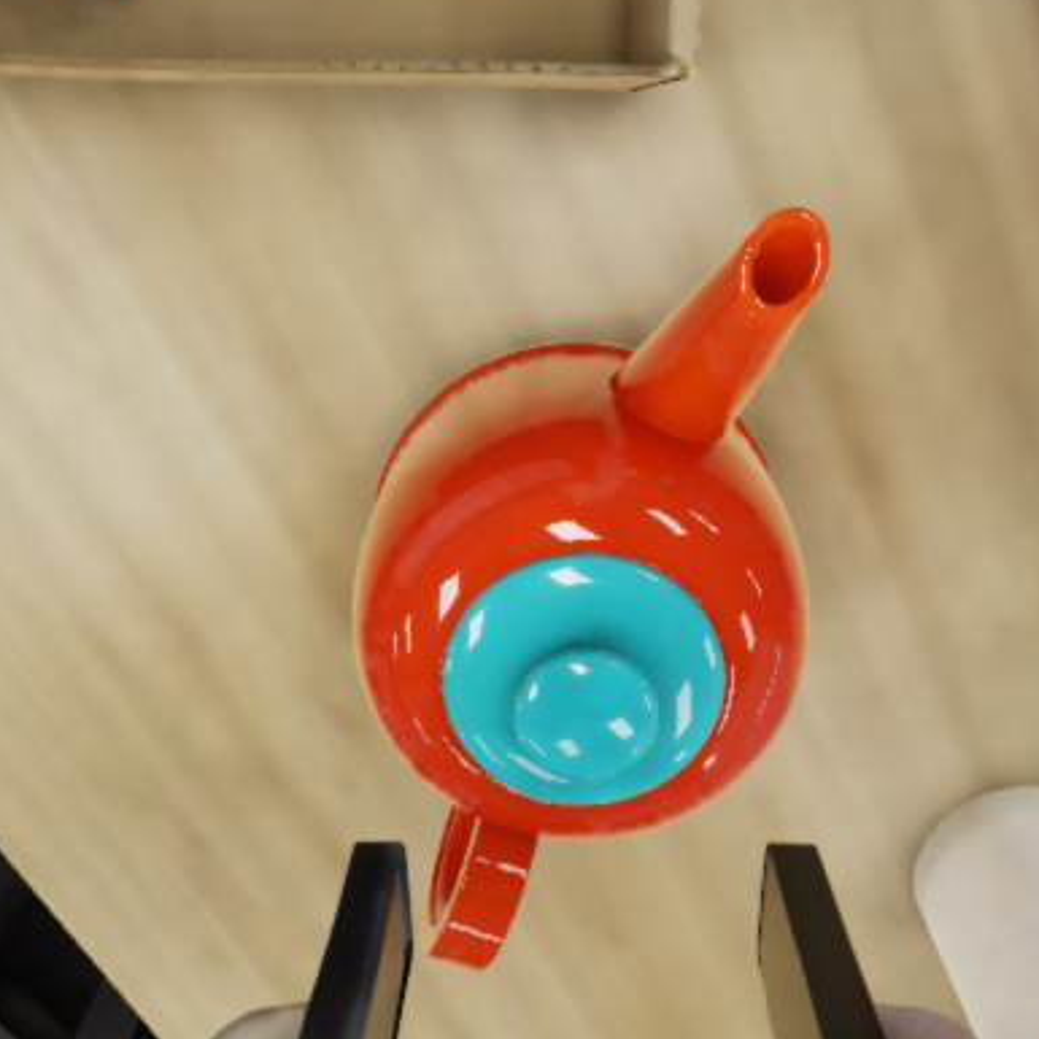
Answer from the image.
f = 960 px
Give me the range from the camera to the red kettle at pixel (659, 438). 191 mm
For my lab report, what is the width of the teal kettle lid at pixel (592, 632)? 56 mm
